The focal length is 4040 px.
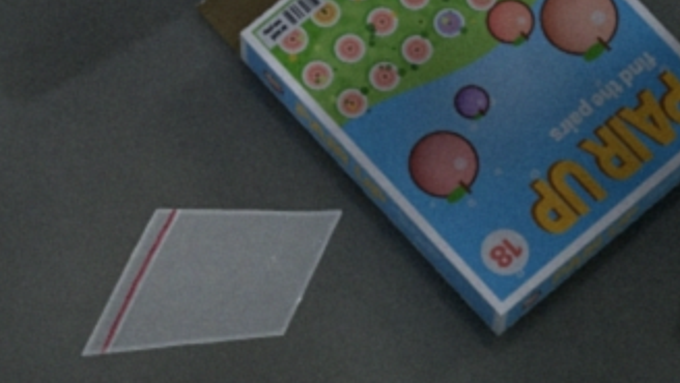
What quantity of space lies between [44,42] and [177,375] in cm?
17.8

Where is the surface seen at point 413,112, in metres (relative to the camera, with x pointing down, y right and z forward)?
(-0.037, 0.034, 1.883)

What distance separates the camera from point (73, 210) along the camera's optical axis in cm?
190.6

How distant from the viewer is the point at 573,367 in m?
1.883

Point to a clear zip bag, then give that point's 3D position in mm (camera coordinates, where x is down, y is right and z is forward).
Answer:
[179,299], at (50, -75, 1884)

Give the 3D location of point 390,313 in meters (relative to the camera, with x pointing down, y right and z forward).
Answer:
(0.057, 0.024, 1.890)

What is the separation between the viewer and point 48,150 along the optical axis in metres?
1.915

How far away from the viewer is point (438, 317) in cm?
189.0

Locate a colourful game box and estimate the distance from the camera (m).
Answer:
(498, 87), 1.887 m

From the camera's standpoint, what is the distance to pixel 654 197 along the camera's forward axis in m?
1.893

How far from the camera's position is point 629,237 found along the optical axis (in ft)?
6.240

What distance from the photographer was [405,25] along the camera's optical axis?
1.896 m

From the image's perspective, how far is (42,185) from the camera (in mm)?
1909
